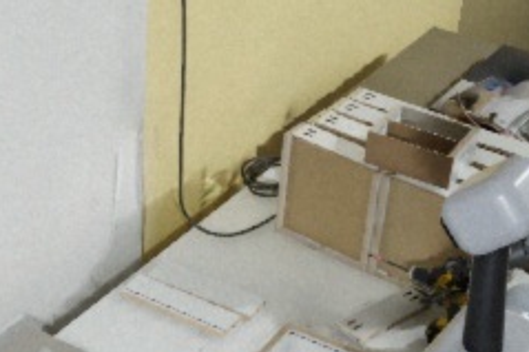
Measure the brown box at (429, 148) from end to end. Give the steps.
True span ≈ 25.8 cm
Edge pixels: (370, 128), (470, 162)
Apparent span = sqrt((470 - 370)^2 + (162 - 128)^2) = 106 px
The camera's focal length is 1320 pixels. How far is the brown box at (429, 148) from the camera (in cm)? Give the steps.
Depth = focal length * true span / apparent span = 1320 * 25.8 / 106 = 321.3 cm
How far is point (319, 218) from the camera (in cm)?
338.3
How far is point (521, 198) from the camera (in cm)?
215.4
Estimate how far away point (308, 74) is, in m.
4.036
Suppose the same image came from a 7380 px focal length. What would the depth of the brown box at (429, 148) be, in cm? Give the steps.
Depth = focal length * true span / apparent span = 7380 * 25.8 / 106 = 1796.3 cm
